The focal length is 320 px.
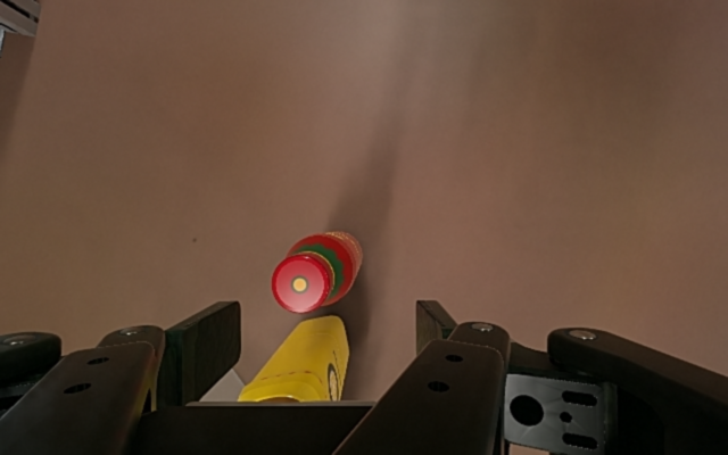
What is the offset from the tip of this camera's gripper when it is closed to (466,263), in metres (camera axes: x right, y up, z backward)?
(0.135, -0.005, -0.254)

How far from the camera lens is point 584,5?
14.58 inches

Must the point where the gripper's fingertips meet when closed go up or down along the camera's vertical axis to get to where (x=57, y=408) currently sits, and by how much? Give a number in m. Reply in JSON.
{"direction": "up", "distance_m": 0.018}

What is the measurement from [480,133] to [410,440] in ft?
1.293

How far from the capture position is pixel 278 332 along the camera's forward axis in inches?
15.16

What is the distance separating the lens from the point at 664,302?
1.205 feet

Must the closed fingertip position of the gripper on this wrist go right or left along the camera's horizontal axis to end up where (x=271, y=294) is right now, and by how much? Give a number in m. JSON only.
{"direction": "left", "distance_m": 0.100}

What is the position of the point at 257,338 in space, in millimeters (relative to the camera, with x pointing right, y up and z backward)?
(-129, -135, -386)

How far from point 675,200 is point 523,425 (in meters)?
0.452

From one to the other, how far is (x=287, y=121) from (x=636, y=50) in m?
0.416

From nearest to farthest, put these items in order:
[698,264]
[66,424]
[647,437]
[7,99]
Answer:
[66,424] → [647,437] → [698,264] → [7,99]

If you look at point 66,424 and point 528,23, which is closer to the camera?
point 66,424

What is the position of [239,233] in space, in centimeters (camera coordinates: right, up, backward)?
(-15.2, -0.8, -38.7)

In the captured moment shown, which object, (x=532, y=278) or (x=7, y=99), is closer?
(x=532, y=278)

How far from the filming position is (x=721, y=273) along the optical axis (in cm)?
36.5

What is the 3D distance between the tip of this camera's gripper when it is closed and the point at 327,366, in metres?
0.152

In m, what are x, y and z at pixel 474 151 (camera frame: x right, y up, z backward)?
(0.131, 0.089, -0.375)

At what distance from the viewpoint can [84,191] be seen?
0.394m

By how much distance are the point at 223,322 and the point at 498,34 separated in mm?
427

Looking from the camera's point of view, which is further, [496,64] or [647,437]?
[496,64]

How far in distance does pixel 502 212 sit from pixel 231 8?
0.409 metres

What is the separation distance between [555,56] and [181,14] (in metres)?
0.453

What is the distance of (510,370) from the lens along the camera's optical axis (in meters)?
0.065

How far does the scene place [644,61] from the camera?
0.368m

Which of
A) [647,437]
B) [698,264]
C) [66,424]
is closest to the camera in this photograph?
[66,424]

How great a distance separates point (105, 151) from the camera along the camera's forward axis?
1.290 ft

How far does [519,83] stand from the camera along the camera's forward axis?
1.225 feet
